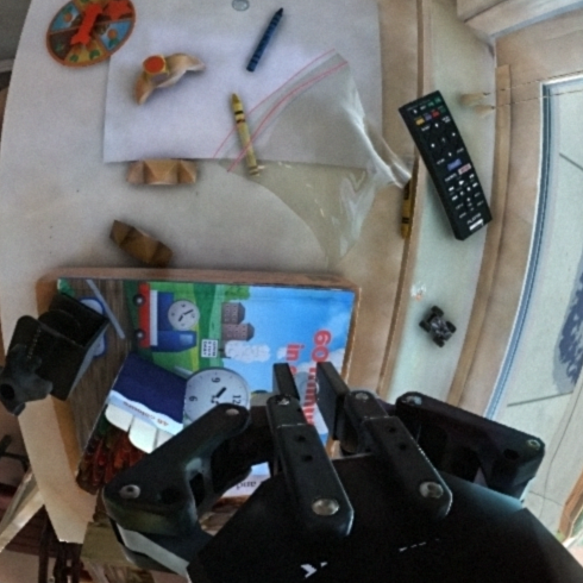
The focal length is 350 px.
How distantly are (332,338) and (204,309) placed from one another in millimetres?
117

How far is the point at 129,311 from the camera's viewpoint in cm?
26.5

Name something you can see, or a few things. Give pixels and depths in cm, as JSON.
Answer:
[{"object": "round spinner", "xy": [86, 14], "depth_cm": 23.3}, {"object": "black remote", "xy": [434, 149], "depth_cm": 26.2}, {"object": "clear plastic bag", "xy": [338, 179], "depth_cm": 26.9}, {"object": "black clamp", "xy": [71, 344], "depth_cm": 19.4}]

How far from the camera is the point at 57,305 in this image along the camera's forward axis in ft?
0.800

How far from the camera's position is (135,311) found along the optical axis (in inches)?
10.49

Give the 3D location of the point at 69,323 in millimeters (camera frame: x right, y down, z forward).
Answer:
(-165, 22, 225)

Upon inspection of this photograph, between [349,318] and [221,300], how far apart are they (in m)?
0.114

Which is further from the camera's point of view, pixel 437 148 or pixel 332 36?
pixel 332 36

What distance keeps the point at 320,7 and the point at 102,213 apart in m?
0.315

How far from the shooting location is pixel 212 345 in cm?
28.9

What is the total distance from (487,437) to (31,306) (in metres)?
0.390

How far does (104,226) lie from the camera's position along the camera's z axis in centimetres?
30.0

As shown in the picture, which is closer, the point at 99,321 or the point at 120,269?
the point at 99,321

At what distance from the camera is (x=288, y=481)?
76mm

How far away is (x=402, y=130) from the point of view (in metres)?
0.350

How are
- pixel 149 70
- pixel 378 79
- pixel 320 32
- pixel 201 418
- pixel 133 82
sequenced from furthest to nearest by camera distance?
1. pixel 378 79
2. pixel 320 32
3. pixel 133 82
4. pixel 149 70
5. pixel 201 418

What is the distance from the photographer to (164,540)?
63 millimetres

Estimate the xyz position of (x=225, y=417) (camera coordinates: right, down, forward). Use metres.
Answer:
(-0.021, 0.041, 0.107)
